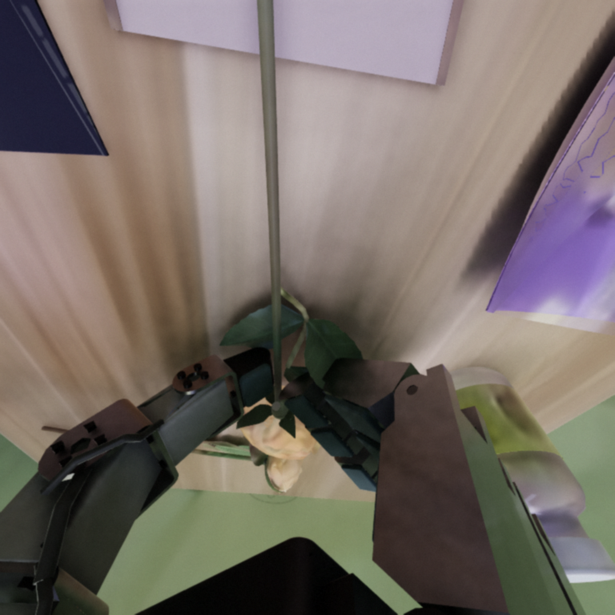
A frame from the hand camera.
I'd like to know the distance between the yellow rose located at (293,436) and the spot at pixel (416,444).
116 millimetres
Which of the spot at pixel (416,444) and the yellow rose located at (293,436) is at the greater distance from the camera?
The yellow rose located at (293,436)
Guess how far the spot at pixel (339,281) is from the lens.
156 millimetres
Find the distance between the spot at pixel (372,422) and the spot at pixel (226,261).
113 millimetres
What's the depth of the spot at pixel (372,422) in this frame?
94 millimetres
